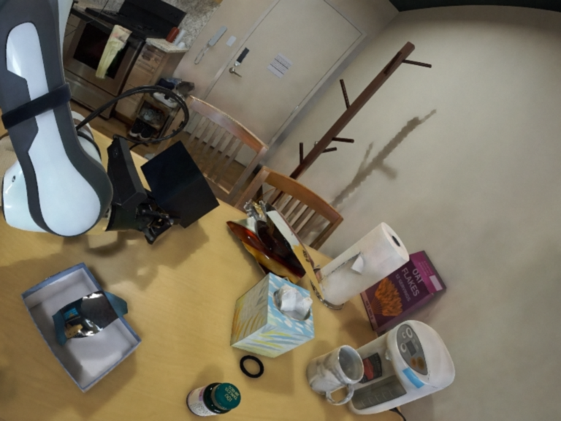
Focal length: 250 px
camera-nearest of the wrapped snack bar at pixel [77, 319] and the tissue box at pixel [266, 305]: the wrapped snack bar
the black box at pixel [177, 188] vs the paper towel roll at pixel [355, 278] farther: the paper towel roll
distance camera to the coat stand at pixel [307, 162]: 130 cm
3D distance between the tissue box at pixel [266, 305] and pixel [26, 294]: 40 cm
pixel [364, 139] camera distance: 151 cm
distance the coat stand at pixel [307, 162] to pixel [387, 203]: 47 cm
